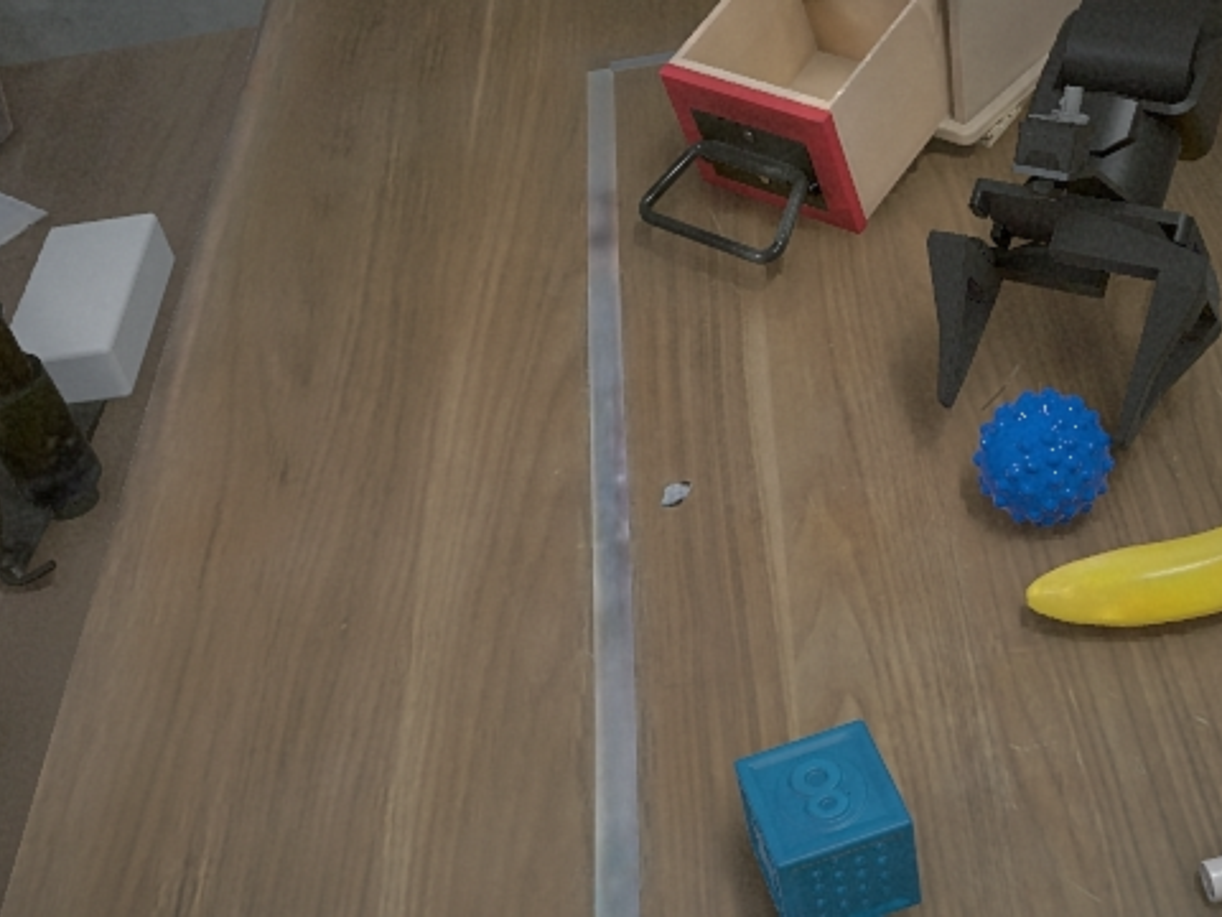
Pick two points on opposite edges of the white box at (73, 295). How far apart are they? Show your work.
Actual span ≈ 8.3 cm
Opposite edges: (28, 281), (154, 322)
Span in pixels = √((154 - 28)² + (322 - 281)²) = 133 px
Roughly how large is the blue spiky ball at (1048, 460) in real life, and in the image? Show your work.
Actual span ≈ 6.0 cm
Opposite edges: (993, 413), (1094, 500)
Span in pixels = √((1094 - 993)² + (500 - 413)²) = 133 px
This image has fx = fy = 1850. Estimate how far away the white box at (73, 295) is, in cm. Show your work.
Depth = focal length × actual span / span in pixels = 1850 × 8.3 / 133 = 115.5 cm
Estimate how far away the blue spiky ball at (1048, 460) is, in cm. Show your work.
Depth = focal length × actual span / span in pixels = 1850 × 6.0 / 133 = 83.5 cm
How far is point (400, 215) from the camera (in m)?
1.13
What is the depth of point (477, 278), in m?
1.07
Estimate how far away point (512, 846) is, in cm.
76.9
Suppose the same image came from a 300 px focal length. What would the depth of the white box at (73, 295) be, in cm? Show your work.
Depth = focal length × actual span / span in pixels = 300 × 8.3 / 133 = 18.7 cm
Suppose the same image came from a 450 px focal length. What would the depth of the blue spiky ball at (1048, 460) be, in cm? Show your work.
Depth = focal length × actual span / span in pixels = 450 × 6.0 / 133 = 20.3 cm
